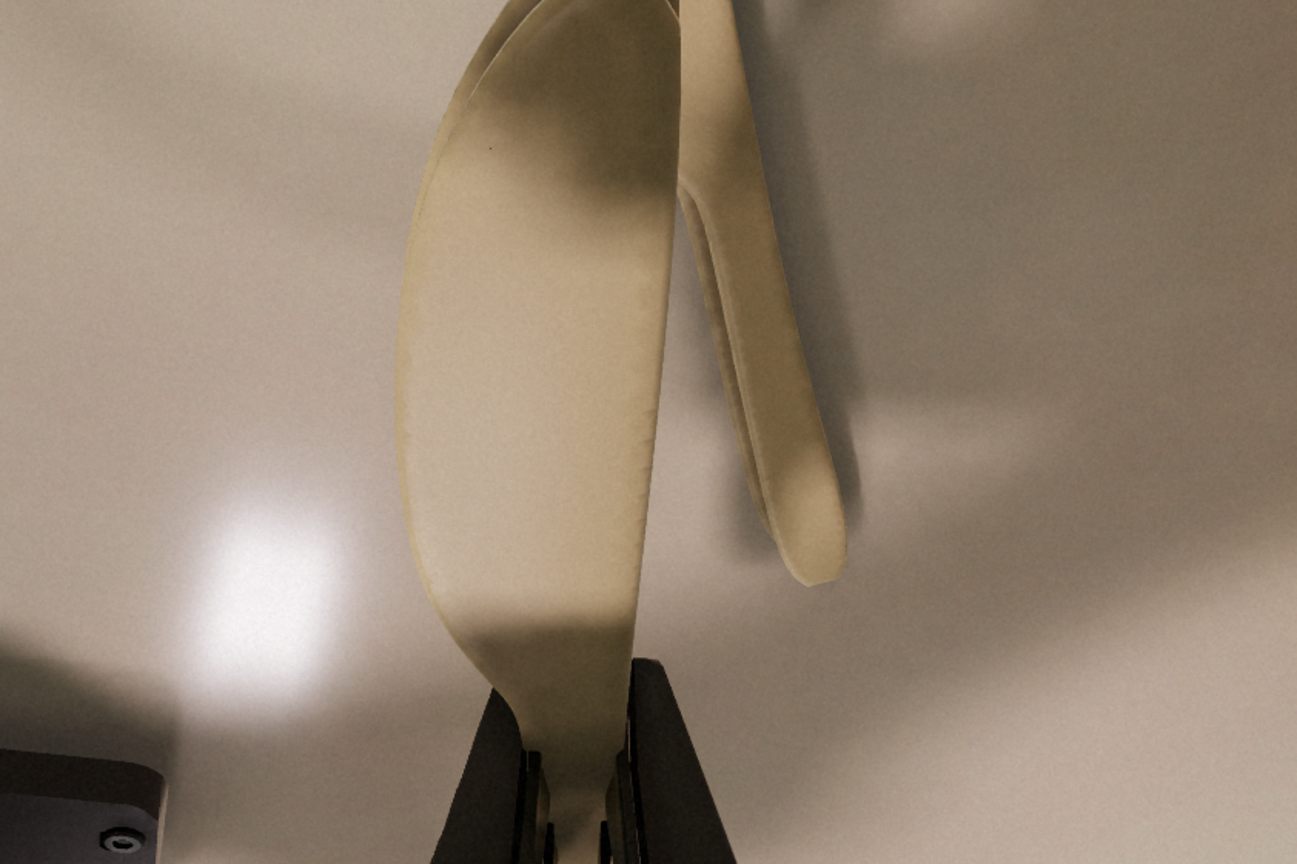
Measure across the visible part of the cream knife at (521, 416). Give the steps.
Physical size ≈ 1.7 cm
Endpoints: (394, 405), (655, 429)
Size in pixels = √((655 − 394)² + (429 − 405)²) = 262 px
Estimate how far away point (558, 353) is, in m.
0.069
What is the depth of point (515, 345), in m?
0.068
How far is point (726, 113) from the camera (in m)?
0.154
